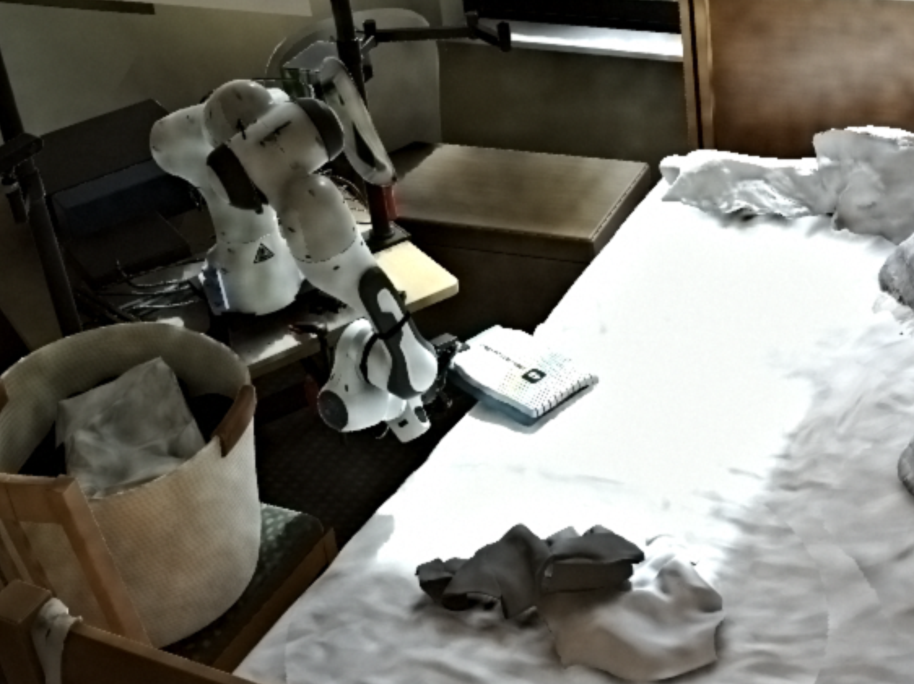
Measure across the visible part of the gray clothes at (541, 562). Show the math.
True span ≈ 29.4 cm
Endpoints: (432, 598), (621, 536)
Apparent span = √((621 - 432)² + (598 - 536)²) = 199 px
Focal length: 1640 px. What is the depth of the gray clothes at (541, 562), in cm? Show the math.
Depth = focal length × true span / apparent span = 1640 × 29.4 / 199 = 242.3 cm
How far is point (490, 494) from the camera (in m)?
2.654
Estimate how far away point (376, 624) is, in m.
2.409
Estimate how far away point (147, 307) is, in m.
2.986
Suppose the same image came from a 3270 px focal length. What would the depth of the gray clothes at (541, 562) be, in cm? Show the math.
Depth = focal length × true span / apparent span = 3270 × 29.4 / 199 = 483.1 cm
